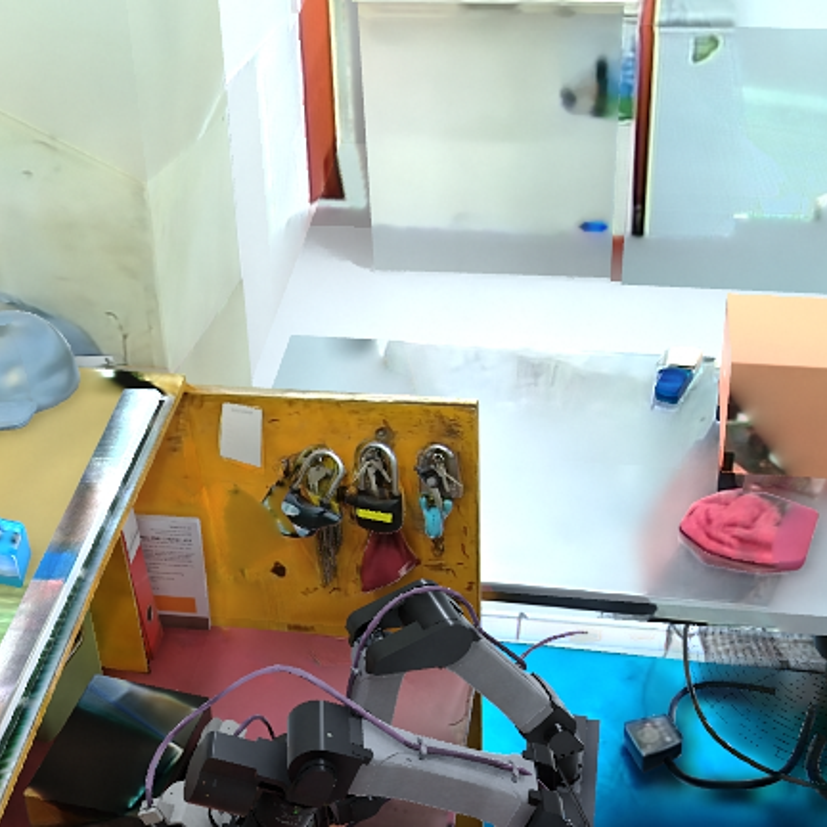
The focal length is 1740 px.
Measure the width of the pink cloth @ column 726, row 536 from the image. Give it in meters. Tell me briefly.

0.2 m or so.

Checking: how far is the dark red pouch @ column 376, row 561 from my camera right now? Give it in meters. Tell me briefly.

Estimated at 2.4 m.

Estimate the distance that separates the blue-grey baseball hat @ column 25, row 376 and the dark red pouch @ column 376, row 561. Give it in meters. Tell me briefly.

Roughly 0.6 m.

